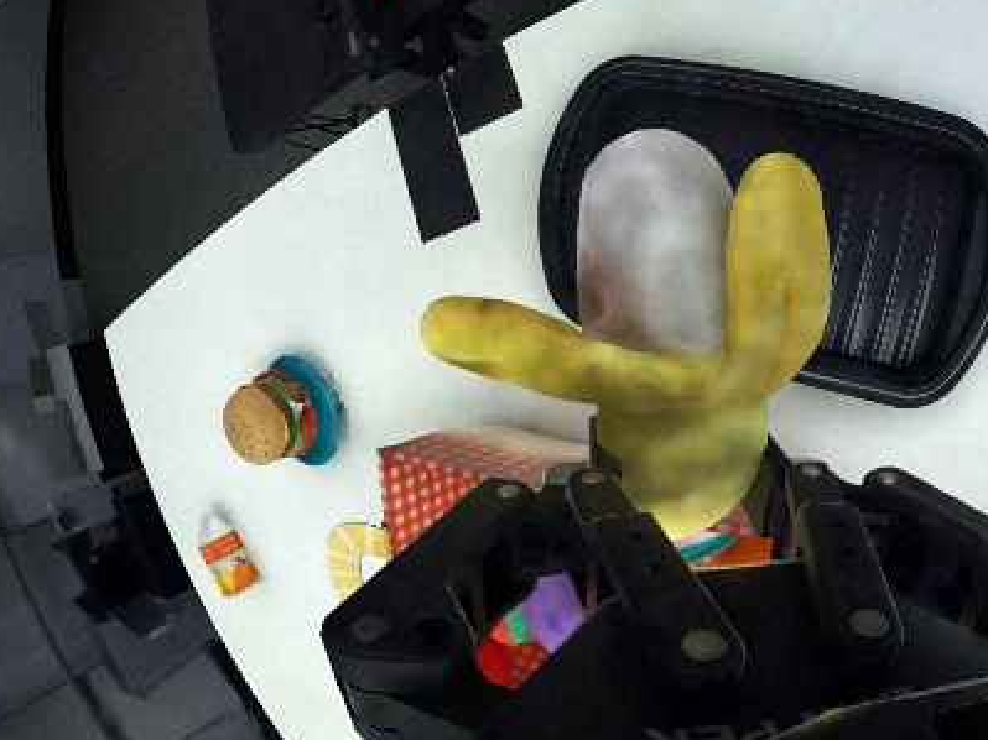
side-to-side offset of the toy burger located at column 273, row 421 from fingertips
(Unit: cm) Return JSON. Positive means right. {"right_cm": -26.2}
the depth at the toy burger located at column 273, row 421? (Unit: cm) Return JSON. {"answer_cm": 39.2}
